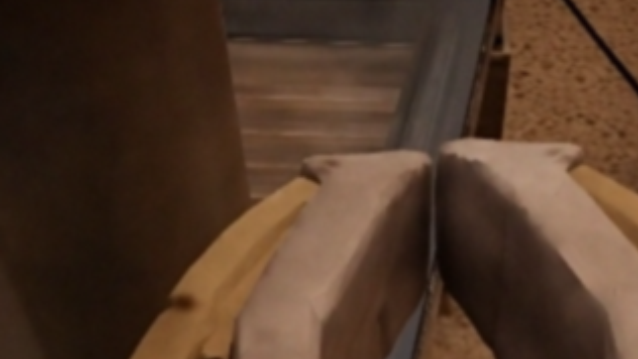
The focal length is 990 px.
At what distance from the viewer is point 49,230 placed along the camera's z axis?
0.10 metres

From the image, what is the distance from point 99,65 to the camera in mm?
106

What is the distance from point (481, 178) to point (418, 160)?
0.46 inches

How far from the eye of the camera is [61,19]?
0.10 metres

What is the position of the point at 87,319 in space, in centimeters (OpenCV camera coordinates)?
(-2.6, 1.6, 11.4)

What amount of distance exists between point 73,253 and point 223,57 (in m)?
0.05

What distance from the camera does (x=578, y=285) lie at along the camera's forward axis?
10.4cm

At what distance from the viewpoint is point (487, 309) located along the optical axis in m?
0.14

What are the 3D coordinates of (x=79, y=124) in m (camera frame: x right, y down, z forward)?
(-0.025, -0.006, 0.104)

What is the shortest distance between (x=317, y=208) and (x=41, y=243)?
0.109ft

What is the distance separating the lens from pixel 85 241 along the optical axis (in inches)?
4.33

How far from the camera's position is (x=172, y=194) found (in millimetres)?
134

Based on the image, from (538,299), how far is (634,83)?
1.46 m

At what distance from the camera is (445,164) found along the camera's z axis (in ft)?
0.43

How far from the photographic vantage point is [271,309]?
10.6 centimetres

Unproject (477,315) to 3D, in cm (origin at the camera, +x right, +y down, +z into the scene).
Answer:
(2.2, 1.9, 13.9)
